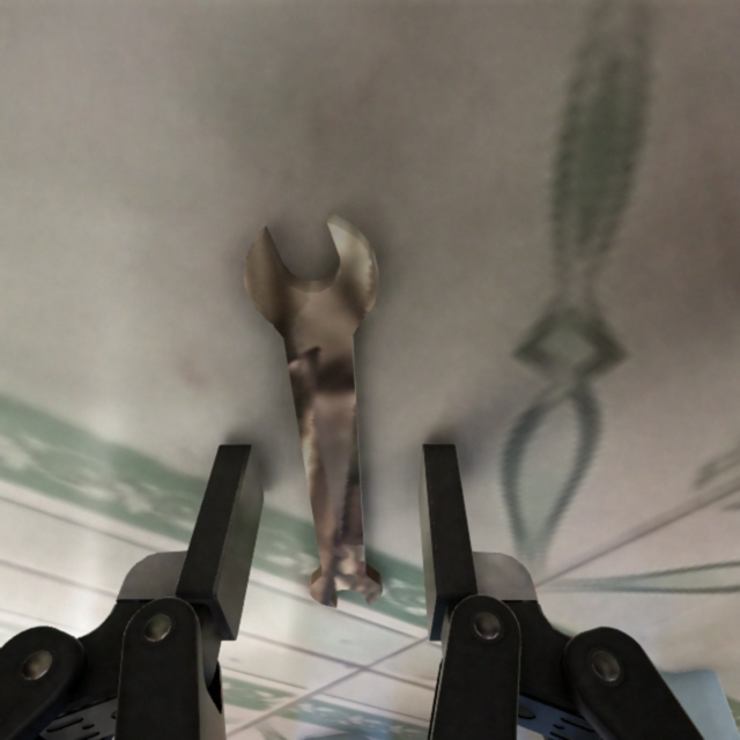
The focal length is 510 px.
The rusty wrench at (332,317) lies at roughly 9 centimeters from the camera.
The distance between the camera and point (171,675) comes out to 8 centimeters.
Point (335,383) lies at roughly 11 centimeters from the camera.
Point (313,579) appears at a camera distance of 16 centimeters.
The z-distance from the camera to point (635,696) is 8 centimeters.
The vector from the rusty wrench at (332,317) to point (313,579) has a length of 10 centimeters.
Point (593,685) lies at roughly 8 centimeters from the camera.
Looking through the camera, point (481,627) is about 9 centimeters away.
